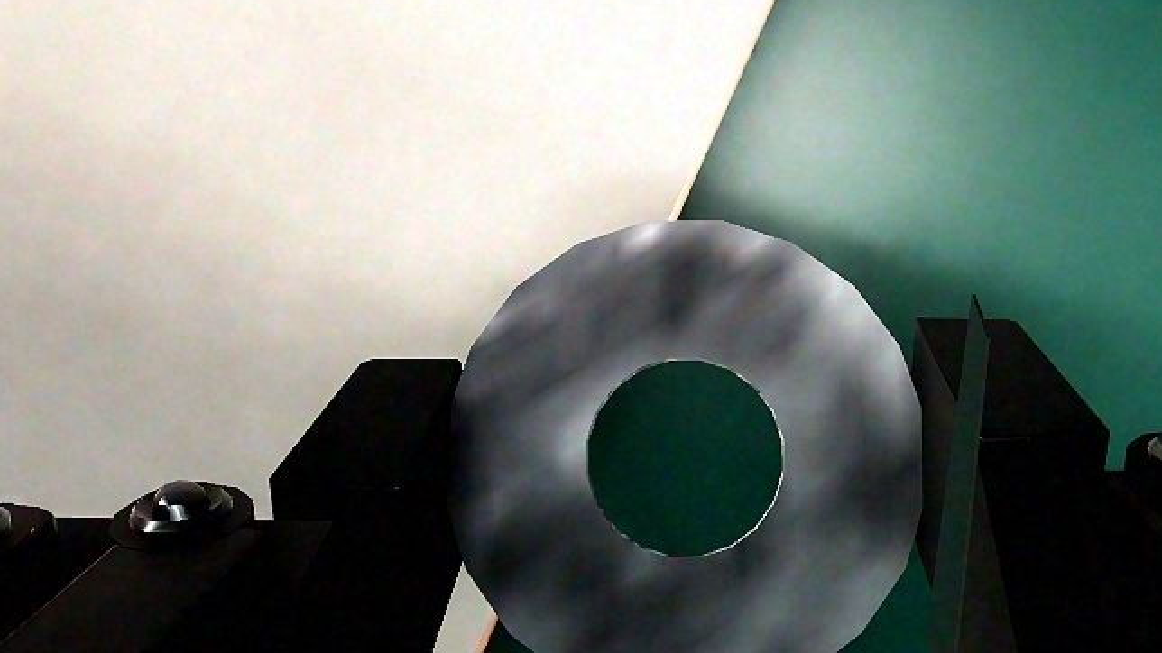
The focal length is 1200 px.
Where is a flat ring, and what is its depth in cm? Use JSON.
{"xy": [774, 588], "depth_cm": 8.2}
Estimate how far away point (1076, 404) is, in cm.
7.2
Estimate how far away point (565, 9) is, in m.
0.136
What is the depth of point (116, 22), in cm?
13.5
